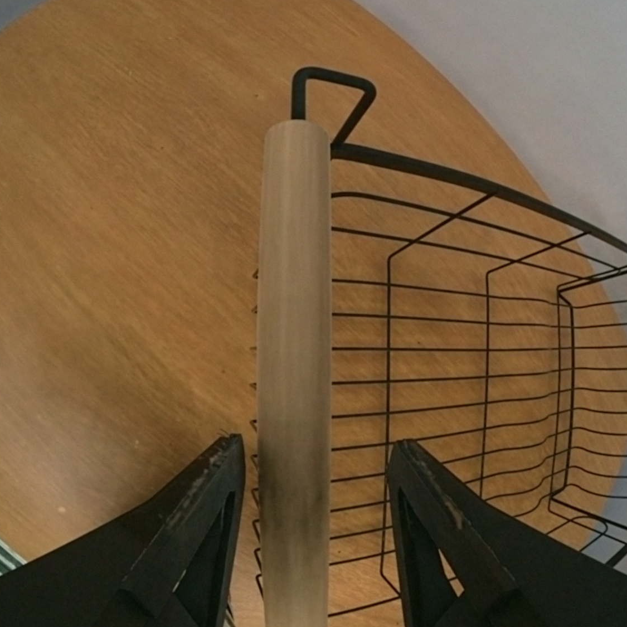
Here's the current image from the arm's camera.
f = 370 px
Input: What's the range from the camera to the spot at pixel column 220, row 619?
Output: 2.4 inches, roughly.
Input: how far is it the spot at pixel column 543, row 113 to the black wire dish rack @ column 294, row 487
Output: Around 19.6 inches.
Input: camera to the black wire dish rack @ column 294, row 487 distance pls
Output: I'd say 3.2 inches.
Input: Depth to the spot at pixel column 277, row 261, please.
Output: I'd estimate 3.5 inches.
